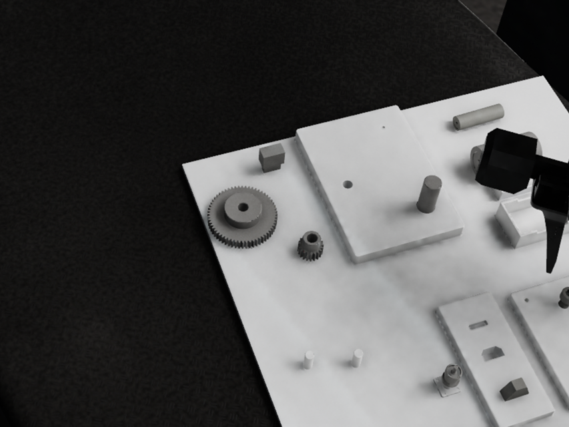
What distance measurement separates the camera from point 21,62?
995 millimetres

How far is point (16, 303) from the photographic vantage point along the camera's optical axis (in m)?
0.84

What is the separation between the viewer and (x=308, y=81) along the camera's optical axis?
1.01 meters

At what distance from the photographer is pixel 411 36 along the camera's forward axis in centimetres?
105.2

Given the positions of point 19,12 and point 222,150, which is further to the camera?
point 19,12

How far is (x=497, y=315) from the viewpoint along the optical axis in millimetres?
844

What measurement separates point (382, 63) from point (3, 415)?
510 millimetres

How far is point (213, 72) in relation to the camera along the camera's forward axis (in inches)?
39.54

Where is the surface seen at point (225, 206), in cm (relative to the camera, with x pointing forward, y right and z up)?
(87.7, -5.2, 0.6)

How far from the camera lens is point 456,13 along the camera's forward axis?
42.39 inches

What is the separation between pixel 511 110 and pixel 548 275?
19.2 centimetres

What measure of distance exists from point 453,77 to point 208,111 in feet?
0.83

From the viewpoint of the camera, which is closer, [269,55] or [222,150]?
[222,150]

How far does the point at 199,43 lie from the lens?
1026mm

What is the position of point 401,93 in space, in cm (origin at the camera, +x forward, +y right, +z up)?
(100.4, 11.7, 12.0)

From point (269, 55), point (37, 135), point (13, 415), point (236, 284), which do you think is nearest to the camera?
point (13, 415)

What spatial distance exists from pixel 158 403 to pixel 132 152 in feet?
0.85

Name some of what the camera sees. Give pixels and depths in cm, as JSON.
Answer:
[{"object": "grey peg", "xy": [434, 185], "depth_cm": 86.8}, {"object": "grey round disc", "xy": [249, 219], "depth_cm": 87.1}, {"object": "small grey gear", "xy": [313, 247], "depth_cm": 86.1}, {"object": "slim grey cylinder", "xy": [482, 118], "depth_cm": 96.7}, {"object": "small grey block", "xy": [266, 153], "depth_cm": 90.6}]
